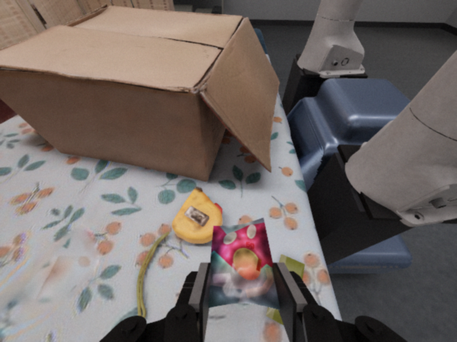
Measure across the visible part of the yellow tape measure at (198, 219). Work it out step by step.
Real span: about 6.7 cm
Edge pixels: (184, 240), (212, 201)
Span in pixels = sqrt((212 - 184)^2 + (240 - 201)^2) = 48 px
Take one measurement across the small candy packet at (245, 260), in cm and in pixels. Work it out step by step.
Real span: about 5.5 cm
Edge pixels: (244, 303), (246, 223)
Span in pixels = sqrt((246 - 244)^2 + (303 - 223)^2) = 80 px
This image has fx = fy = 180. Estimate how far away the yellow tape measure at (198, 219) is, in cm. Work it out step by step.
Distance = focal length * real span / span in pixels = 180 * 6.7 / 48 = 25.1 cm
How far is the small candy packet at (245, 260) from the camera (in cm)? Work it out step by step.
Distance = focal length * real span / span in pixels = 180 * 5.5 / 80 = 12.4 cm
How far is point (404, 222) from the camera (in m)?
0.30
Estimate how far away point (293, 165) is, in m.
0.37
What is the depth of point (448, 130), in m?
0.21
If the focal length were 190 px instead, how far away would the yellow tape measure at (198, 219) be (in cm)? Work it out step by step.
Distance = focal length * real span / span in pixels = 190 * 6.7 / 48 = 26.5 cm
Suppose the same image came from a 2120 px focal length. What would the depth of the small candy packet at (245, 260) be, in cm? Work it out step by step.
Distance = focal length * real span / span in pixels = 2120 * 5.5 / 80 = 145.8 cm
